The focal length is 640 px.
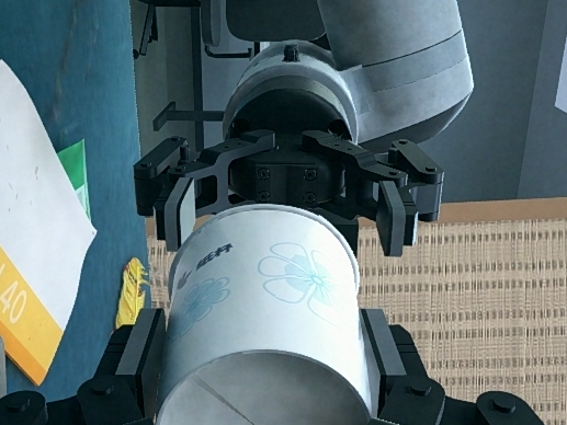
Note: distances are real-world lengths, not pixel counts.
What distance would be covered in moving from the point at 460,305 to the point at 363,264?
172 millimetres

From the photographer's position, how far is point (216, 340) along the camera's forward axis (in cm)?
15.1

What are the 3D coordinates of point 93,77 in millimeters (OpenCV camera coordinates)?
(-190, -135, 637)

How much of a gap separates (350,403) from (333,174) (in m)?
0.179

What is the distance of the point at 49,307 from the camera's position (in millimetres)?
497

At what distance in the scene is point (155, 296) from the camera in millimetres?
1086

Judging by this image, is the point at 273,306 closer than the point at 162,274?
Yes

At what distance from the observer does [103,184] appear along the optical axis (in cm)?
67.8

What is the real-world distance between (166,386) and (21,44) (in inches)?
15.43

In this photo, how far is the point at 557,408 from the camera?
1061 mm

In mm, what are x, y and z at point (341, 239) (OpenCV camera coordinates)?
(20, 9, 223)

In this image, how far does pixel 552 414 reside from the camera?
106.1cm

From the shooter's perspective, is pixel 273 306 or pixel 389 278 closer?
pixel 273 306

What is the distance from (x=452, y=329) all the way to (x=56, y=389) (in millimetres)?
709

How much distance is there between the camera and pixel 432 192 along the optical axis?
30.3 centimetres

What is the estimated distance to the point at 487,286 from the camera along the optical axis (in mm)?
1080

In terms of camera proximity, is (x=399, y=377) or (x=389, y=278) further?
(x=389, y=278)
